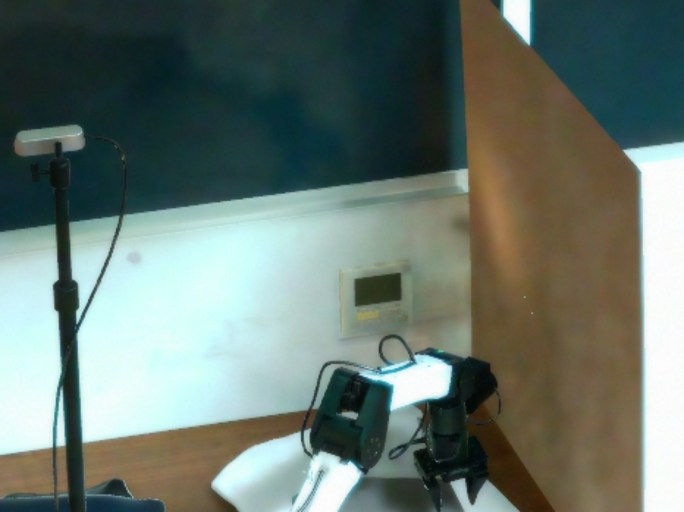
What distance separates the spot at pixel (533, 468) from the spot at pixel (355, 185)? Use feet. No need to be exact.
Around 2 feet.

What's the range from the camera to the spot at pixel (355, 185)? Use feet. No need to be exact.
Around 15 feet.

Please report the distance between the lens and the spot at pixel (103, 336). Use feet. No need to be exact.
Around 15 feet.

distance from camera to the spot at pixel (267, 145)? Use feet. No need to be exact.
Around 15 feet.

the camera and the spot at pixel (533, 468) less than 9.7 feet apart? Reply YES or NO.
NO.

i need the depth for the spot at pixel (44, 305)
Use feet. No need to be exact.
Around 15 feet.

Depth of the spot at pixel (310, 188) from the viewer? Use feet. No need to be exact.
Around 15 feet.

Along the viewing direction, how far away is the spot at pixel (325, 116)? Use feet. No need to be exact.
Around 15 feet.

